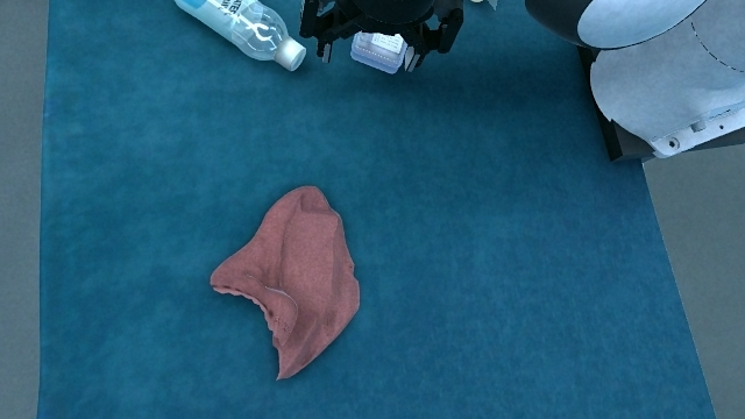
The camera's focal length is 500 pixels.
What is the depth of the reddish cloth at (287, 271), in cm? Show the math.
Physical span ≈ 13.5 cm
Endpoints: (257, 230), (336, 336)
Apparent span = √((336 − 257)² + (336 − 230)²) = 132 px
Distance = focal length × physical span ÷ apparent span = 500 × 13.5 ÷ 132 = 51.1 cm
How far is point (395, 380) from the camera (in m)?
0.512
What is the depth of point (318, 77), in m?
0.576
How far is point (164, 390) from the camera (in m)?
0.474
